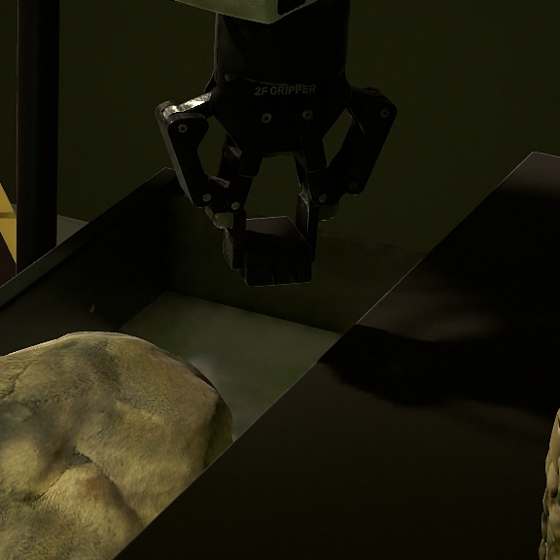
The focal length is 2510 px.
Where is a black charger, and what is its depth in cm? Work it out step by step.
Pixel: (277, 256)
Edge pixels: (243, 253), (310, 248)
Size in pixels = √((310 − 243)² + (253 − 248)²) = 67 px
True size ≈ 3.9 cm
Distance from the camera = focal length × true size / size in pixels = 2510 × 3.9 / 67 = 146.1 cm
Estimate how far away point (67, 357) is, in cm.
152.5
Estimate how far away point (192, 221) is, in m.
1.80
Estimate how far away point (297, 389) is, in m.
1.42
